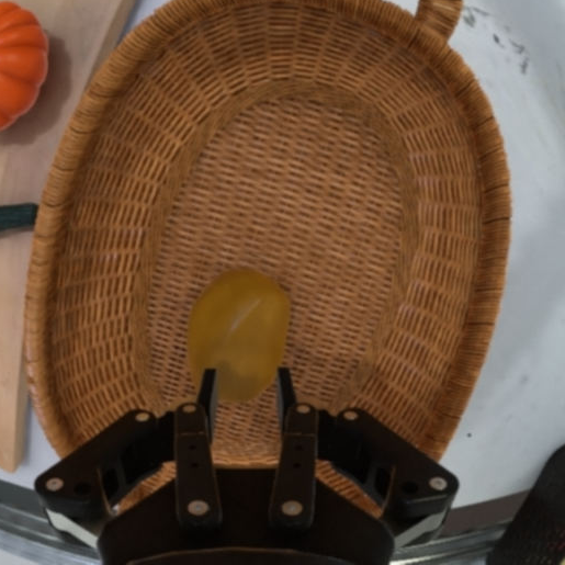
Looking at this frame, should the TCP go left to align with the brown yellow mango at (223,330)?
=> Yep.
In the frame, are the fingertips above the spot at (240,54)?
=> Nope.
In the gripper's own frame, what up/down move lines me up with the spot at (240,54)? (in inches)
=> The gripper's vertical error to the spot at (240,54), expressed in its own frame, is 7.1 inches up.
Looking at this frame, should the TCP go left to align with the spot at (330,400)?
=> Nope.
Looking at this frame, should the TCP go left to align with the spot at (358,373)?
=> Nope.
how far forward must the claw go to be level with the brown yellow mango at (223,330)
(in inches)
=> Roughly 0.8 inches ahead of the tips.
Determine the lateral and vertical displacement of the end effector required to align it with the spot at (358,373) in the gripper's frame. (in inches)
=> Aligning the claw with the spot at (358,373) in the end effector's frame takes 3.3 inches to the right and 1.6 inches down.
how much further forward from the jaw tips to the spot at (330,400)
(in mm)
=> Something like 82 millimeters.
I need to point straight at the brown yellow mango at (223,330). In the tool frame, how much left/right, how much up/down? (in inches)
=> Go 0.5 inches to the left and 0.8 inches up.
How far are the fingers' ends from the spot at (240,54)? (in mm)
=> 189 millimeters, roughly.
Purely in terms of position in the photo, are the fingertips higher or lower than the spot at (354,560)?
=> In the photo, the fingertips appear higher than the spot at (354,560).
